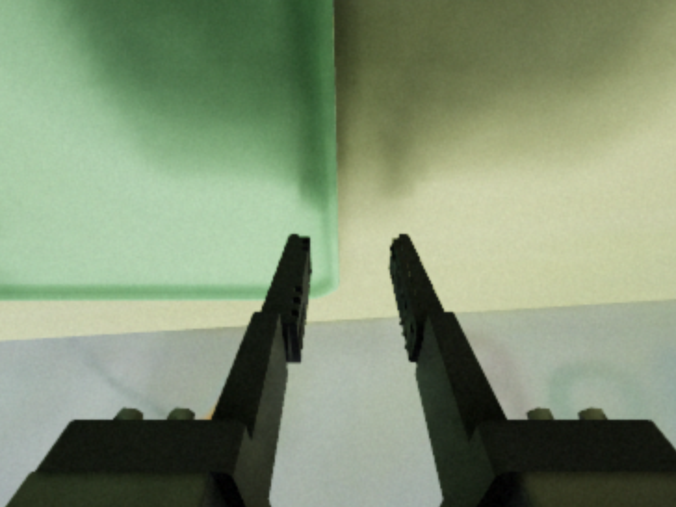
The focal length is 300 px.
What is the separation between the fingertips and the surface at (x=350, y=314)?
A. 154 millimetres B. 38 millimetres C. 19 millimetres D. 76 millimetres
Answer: A
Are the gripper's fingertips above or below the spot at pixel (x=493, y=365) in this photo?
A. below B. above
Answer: B
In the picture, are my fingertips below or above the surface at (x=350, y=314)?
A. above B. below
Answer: A
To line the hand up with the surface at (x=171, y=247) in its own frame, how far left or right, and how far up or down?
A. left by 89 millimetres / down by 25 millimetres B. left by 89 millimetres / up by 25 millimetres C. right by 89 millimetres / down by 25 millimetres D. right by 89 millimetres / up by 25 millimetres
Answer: A
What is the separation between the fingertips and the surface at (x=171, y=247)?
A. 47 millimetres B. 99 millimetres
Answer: B
